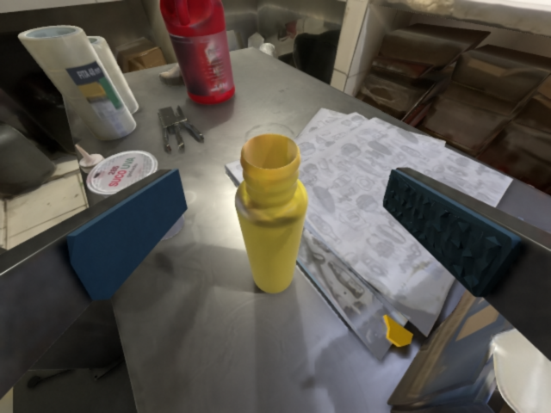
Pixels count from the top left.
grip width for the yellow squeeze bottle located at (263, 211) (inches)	1.9
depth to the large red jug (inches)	17.9
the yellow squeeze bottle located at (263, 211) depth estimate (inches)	5.3
